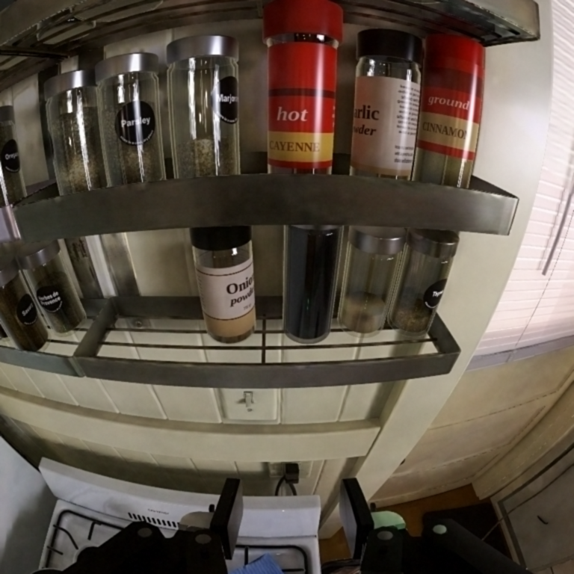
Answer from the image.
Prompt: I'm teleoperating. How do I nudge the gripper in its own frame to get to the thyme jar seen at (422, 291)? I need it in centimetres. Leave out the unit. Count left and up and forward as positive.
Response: [-10.4, 9.9, 9.0]

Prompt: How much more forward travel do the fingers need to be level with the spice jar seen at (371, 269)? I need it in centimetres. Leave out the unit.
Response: 7.9

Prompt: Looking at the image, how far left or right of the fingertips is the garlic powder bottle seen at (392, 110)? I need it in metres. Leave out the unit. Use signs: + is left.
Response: -0.058

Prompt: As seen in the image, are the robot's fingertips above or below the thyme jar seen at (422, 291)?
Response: below

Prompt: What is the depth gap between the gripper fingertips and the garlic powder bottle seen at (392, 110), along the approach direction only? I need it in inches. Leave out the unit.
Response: 0.5

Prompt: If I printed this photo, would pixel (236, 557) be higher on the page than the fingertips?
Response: nope

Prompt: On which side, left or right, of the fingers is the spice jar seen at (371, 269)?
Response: right

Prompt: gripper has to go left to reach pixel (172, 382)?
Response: yep

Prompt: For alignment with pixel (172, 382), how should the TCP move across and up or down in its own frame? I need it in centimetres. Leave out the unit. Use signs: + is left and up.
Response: [8.7, 3.1]

